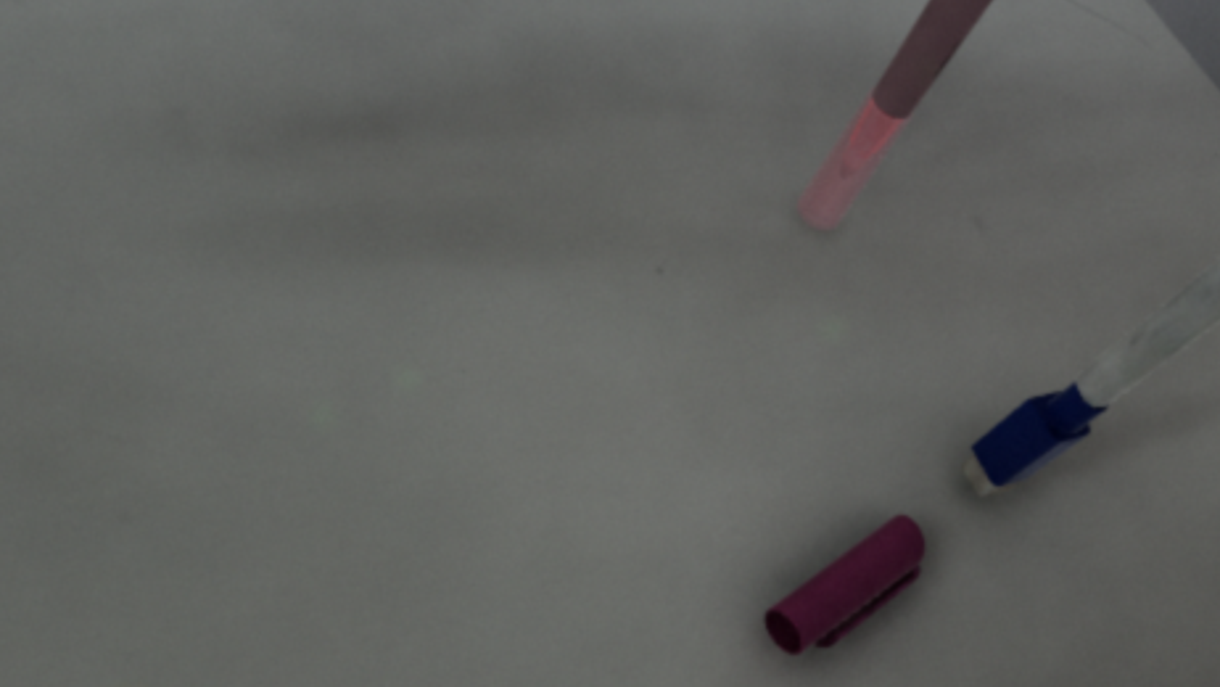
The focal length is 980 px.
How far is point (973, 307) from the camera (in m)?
0.280
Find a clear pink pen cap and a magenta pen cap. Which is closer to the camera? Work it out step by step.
Clear pink pen cap: pixel (872, 144), depth ≈ 24.7 cm
Magenta pen cap: pixel (854, 582), depth ≈ 20.4 cm
Depths: 20.4 < 24.7
Closer to the camera: magenta pen cap
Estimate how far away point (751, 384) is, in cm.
23.7
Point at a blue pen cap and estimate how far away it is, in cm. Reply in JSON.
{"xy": [1054, 434], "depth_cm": 21.8}
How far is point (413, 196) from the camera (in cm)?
22.9
